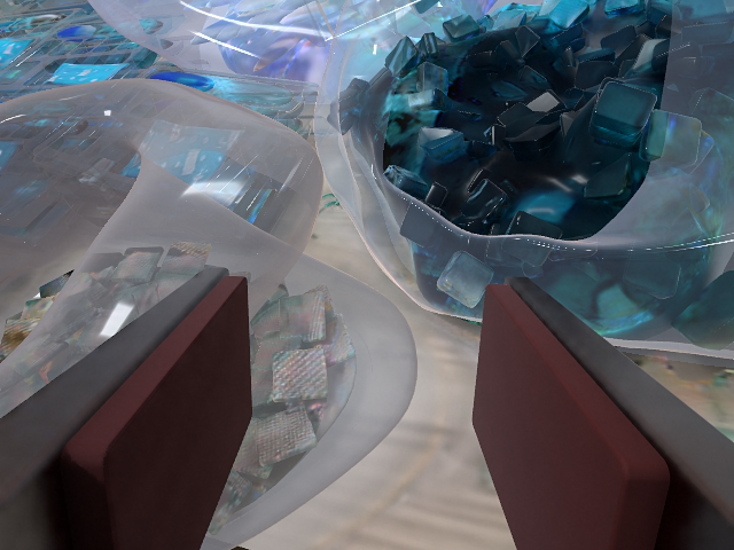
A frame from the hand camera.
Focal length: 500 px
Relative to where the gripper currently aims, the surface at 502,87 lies 0.068 m to the right and 0.051 m up.
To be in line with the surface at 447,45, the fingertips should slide 0.043 m to the right.
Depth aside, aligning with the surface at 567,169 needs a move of 0.074 m to the right and 0.018 m up.
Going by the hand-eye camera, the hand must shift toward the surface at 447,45 up.
